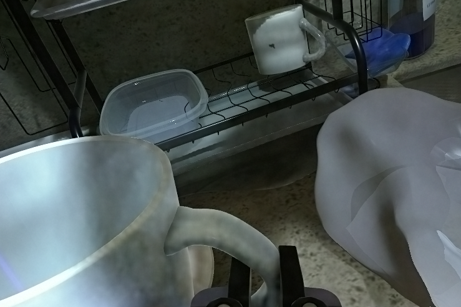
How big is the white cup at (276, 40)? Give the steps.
Physical span ≈ 11.3 cm
Edges: (252, 48), (318, 29)
Span in pixels = √((318 − 252)² + (48 − 29)²) = 69 px
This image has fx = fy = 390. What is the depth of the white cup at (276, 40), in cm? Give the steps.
Distance from the camera = focal length × physical span / span in pixels = 390 × 11.3 / 69 = 63.9 cm
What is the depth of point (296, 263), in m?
0.147
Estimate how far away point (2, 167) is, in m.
0.177
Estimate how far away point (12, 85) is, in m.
0.741
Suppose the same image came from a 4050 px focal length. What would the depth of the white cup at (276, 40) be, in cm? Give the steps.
Distance from the camera = focal length × physical span / span in pixels = 4050 × 11.3 / 69 = 663.3 cm
